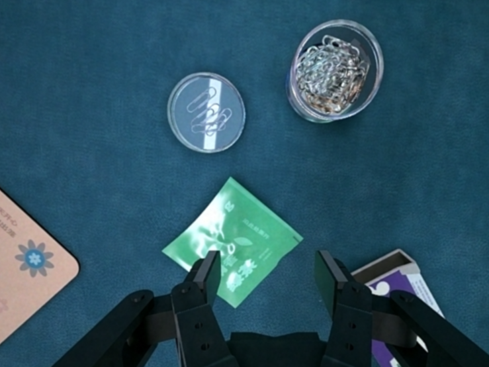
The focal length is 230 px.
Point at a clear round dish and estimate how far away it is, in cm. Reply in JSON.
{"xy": [190, 93], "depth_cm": 17.9}
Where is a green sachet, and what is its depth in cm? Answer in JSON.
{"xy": [231, 224], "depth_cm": 19.3}
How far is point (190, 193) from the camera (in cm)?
19.7
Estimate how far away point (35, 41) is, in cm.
17.2
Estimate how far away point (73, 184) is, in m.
0.195
